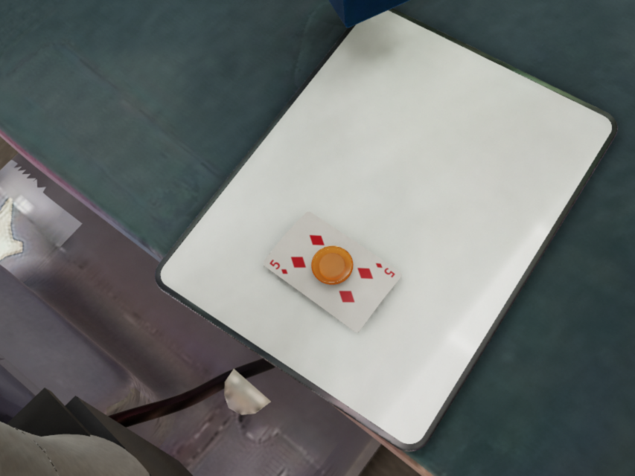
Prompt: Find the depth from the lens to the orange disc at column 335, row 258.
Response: around 55 cm

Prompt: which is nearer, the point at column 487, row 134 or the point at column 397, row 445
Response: the point at column 397, row 445

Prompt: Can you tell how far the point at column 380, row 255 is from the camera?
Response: around 57 cm

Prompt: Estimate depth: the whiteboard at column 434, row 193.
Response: around 58 cm

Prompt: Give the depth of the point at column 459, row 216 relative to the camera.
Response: around 57 cm

